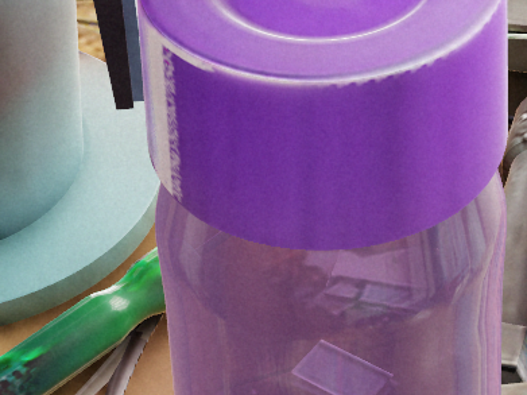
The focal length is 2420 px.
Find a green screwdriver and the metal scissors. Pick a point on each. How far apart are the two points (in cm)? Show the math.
Green screwdriver: pixel (62, 353), depth ~ 73.3 cm
Metal scissors: pixel (111, 371), depth ~ 74.5 cm
Difference across the image ~ 1.5 cm
Depth difference = 74.5 - 73.3 = 1.2 cm
Straight-line distance = sqrt(difference across the image**2 + depth difference**2) = sqrt(1.5**2 + 1.2**2) = 1.9 cm
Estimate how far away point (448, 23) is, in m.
0.459
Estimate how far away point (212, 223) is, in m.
0.474
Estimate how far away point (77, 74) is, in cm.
78.6
